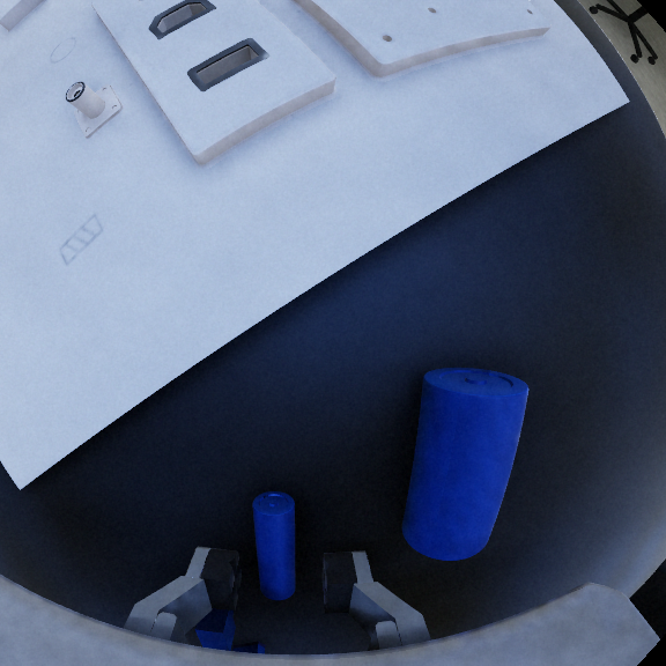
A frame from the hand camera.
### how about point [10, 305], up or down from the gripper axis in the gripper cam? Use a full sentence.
In image space, the end effector points at point [10, 305] after moving up.

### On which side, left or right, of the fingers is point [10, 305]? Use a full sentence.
Measured against the claw, point [10, 305] lies left.

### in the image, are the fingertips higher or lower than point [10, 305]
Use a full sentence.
The fingertips are lower in the image.

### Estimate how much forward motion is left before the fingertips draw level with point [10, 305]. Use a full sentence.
Looking down the gripper's axis, the fingertips are behind point [10, 305] by 0.007 m.

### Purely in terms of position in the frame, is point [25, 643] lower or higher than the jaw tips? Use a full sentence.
Point [25, 643] is lower in the frame.

